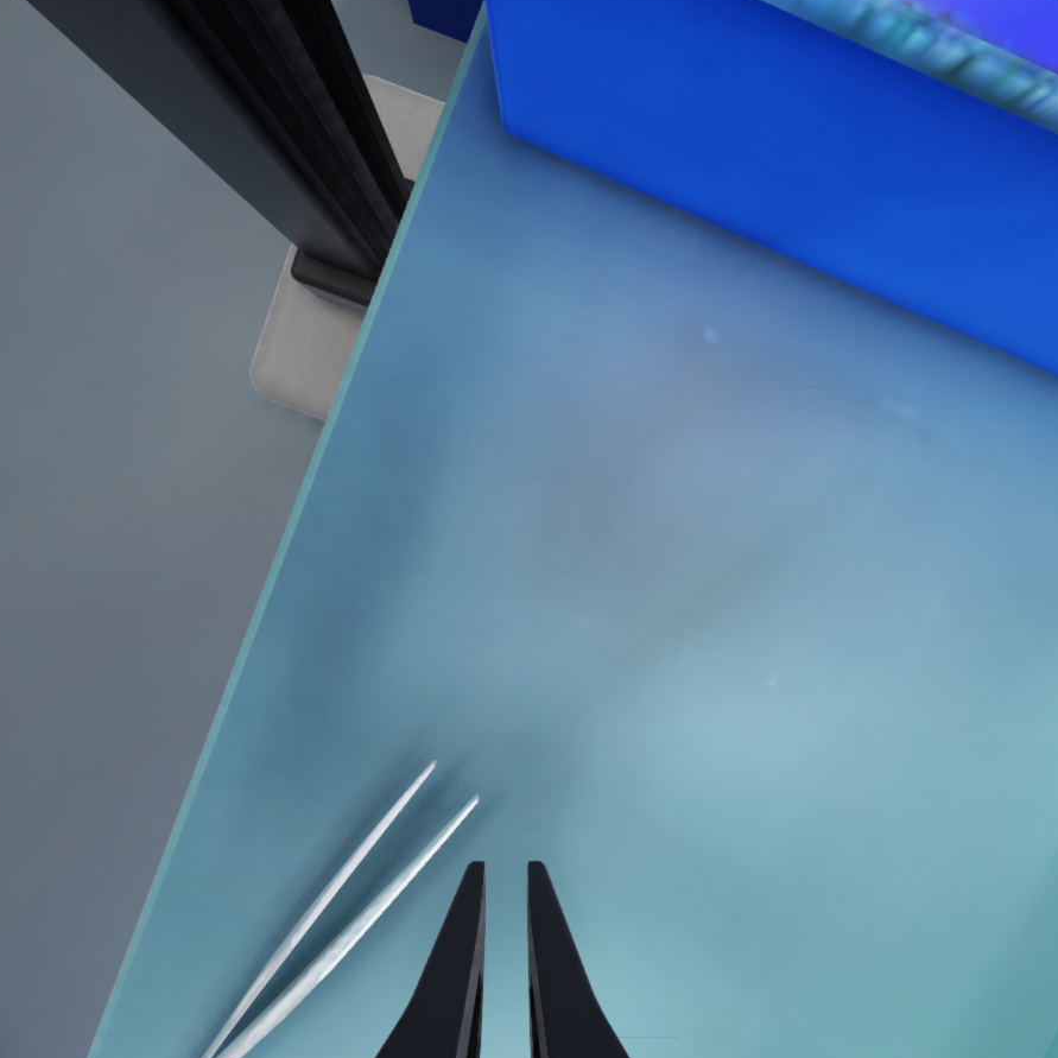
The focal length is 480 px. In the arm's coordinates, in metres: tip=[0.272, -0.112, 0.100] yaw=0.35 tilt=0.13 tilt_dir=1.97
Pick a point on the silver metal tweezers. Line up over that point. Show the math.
Silver metal tweezers: at (248, 1040)
Spot straight below the gripper: (509, 770)
Offset right in the image ≈ -0.071 m
Offset up in the image ≈ -0.071 m
Image right, in the arm's axes = (cos(yaw), sin(yaw)) = (cos(0.35), sin(0.35)) = (0.939, 0.343)
Image up, in the arm's axes = (-sin(yaw), cos(yaw)) = (-0.343, 0.939)
Move = offset right × image right + offset up × image up = -0.071 × (0.939, 0.343) + (-0.071) × (-0.343, 0.939) = (-0.042, -0.091) m
New position = tip + move = (0.272, -0.112) + (-0.042, -0.091) = (0.230, -0.203) m
Length of the move = √((-0.042)² + (-0.091)²) = 0.100 m
Lined up to begin with (within 0.02 m)? 0.100 ≥ 0.02, so no
